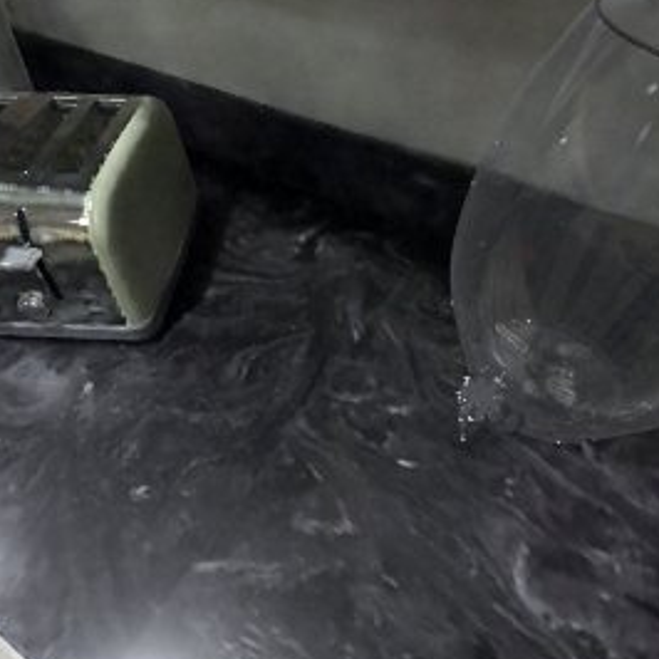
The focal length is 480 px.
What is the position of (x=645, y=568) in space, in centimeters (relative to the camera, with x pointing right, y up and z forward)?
(25.6, -19.8, 38.0)

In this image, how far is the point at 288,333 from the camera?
0.539 m

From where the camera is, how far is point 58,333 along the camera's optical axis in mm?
520

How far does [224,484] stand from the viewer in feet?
1.407

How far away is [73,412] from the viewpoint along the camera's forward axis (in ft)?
1.566

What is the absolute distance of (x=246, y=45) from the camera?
2.006 ft

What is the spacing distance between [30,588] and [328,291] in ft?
1.312

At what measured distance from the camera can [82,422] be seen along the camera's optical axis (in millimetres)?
470

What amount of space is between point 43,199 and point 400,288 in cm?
37.7

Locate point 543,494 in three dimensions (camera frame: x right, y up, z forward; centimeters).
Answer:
(19.0, -15.0, 42.0)

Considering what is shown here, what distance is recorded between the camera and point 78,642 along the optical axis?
35.3cm

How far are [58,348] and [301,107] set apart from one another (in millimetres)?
417

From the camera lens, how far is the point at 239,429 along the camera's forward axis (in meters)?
0.463

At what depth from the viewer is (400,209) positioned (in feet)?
2.090

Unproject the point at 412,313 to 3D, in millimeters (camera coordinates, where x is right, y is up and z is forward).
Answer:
(95, 14, 555)
